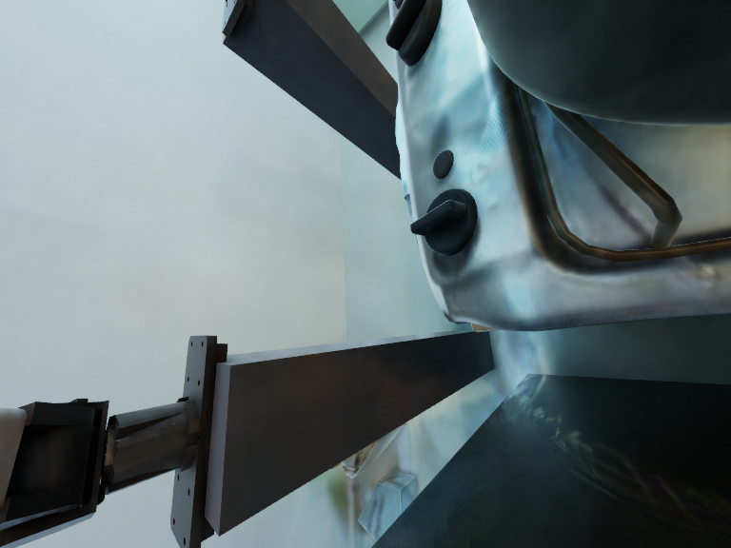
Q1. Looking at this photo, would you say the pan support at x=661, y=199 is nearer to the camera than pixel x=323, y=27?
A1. Yes.

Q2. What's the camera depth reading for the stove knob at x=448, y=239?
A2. Somewhere near 162 mm.

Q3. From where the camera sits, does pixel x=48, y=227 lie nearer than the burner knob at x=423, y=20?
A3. No.

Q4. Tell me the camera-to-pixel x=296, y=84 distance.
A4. Its depth is about 530 mm.

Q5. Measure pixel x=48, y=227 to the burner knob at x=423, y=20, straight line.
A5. Roughly 1025 mm.

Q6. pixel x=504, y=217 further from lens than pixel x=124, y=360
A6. No.

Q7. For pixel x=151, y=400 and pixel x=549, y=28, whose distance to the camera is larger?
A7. It would be pixel x=151, y=400.

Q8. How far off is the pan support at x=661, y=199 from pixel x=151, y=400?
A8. I get 1093 mm.

